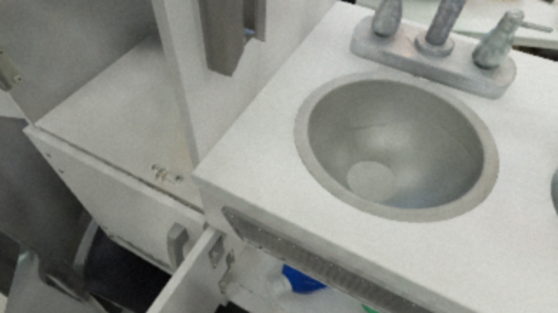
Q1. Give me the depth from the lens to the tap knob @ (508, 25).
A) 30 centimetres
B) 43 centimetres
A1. A

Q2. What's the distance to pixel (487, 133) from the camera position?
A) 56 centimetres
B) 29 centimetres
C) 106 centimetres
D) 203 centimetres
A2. B

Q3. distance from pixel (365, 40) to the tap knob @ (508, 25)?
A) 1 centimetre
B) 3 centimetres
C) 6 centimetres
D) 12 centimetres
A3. D

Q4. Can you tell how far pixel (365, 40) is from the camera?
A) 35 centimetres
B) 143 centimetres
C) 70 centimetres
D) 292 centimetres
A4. A

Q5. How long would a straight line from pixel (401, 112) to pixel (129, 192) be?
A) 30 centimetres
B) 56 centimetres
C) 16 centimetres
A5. A

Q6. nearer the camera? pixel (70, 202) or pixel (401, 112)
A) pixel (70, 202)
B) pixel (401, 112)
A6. B

